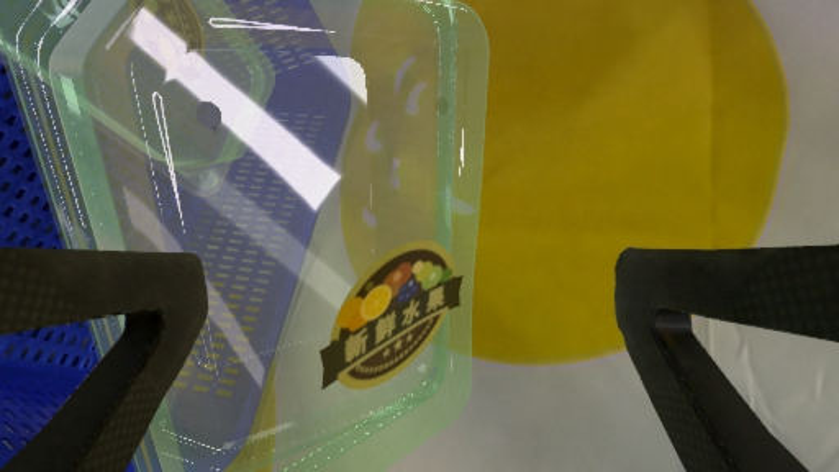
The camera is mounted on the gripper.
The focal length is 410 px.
> What's the spacing between the jaw tips and the sticker @ (372, 320), in millimeters? Answer in a sentence.
I'd put it at 45 mm.
> What's the spacing between the jaw tips and point (407, 318), in millimeters? Answer in a sentence.
I'd put it at 56 mm.
> What's the spacing between the jaw tips and point (418, 281), in millimeters? Answer in a sentence.
I'd put it at 52 mm.
> What's the spacing between the jaw tips and point (366, 379), in millimeters? Answer in a sentence.
I'd put it at 59 mm.
